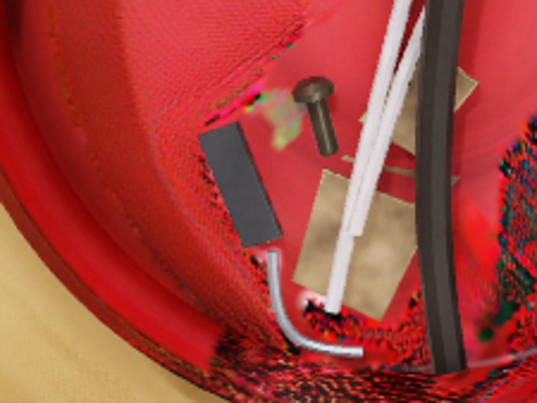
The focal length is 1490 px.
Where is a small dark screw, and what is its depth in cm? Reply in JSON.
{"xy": [318, 89], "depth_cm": 18.9}
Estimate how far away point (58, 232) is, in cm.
18.7
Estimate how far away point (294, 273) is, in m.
0.20
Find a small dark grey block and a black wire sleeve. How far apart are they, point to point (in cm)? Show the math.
Small dark grey block: at (247, 218), depth ≈ 19.5 cm
Black wire sleeve: at (433, 227), depth ≈ 19.2 cm
Difference in the image plane ≈ 2.4 cm
Depth difference = 19.5 - 19.2 = 0.3 cm
Straight-line distance = sqrt(difference in the image plane^2 + depth difference^2) = sqrt(2.4^2 + 0.3^2) = 2.4 cm
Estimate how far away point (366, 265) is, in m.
0.20
